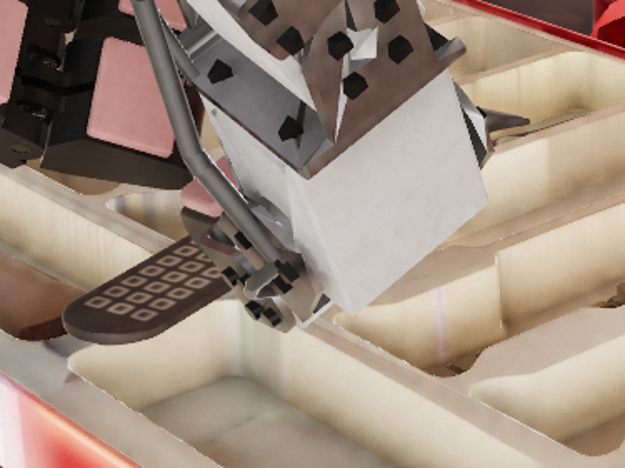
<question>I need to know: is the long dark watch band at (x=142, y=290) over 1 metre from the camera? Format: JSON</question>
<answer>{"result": false}</answer>
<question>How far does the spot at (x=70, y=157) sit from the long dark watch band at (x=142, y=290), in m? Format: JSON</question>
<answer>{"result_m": 0.033}</answer>
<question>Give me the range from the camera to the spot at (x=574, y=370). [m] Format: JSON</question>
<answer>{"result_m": 0.479}</answer>
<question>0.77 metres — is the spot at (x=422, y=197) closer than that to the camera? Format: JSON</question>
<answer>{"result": true}</answer>
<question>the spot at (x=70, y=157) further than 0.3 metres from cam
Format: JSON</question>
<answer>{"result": true}</answer>
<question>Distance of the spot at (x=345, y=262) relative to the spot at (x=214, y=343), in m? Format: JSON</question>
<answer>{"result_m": 0.126}</answer>
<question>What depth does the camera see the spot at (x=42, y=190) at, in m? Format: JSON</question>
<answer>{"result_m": 0.572}</answer>
